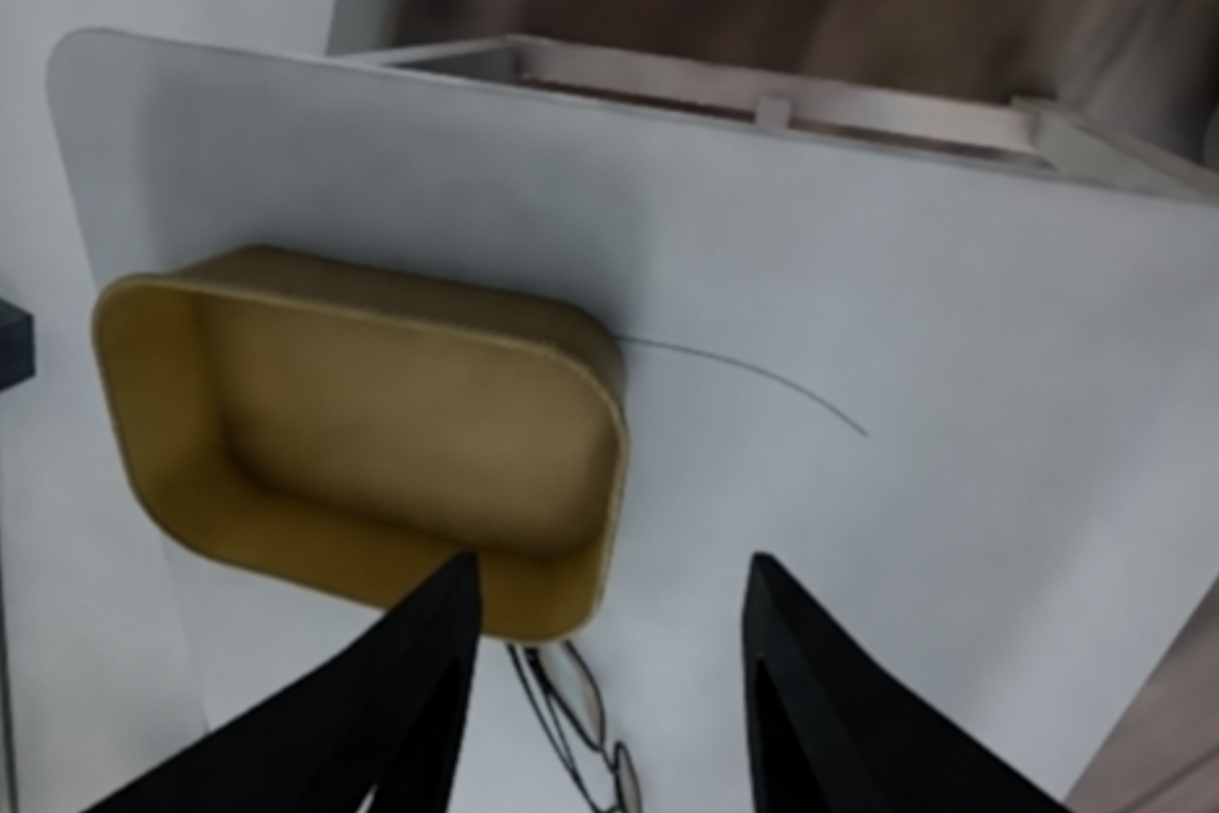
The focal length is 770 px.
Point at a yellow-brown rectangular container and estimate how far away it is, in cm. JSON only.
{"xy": [357, 422], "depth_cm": 28.0}
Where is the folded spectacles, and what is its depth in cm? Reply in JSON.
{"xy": [560, 671], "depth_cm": 30.1}
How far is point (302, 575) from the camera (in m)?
0.27
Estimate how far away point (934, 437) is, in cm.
23.9
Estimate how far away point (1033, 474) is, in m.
0.24
